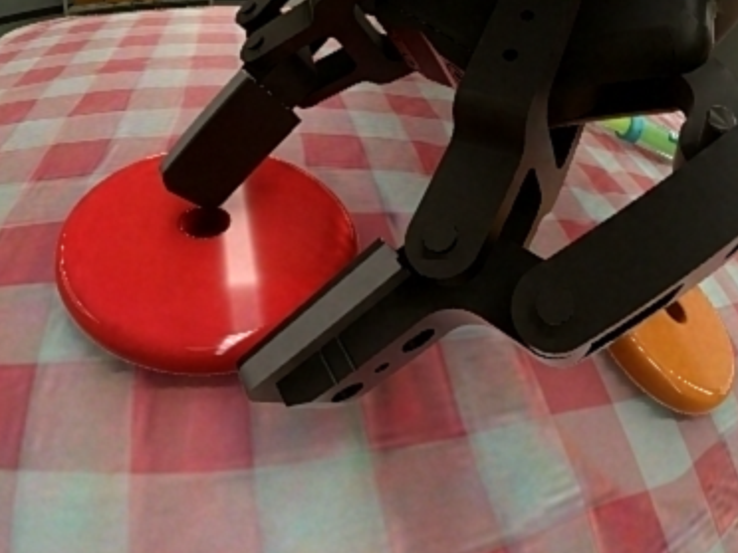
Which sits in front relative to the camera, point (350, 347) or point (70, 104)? Point (350, 347)
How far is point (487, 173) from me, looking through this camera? 0.062 meters
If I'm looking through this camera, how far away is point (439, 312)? 0.067 meters
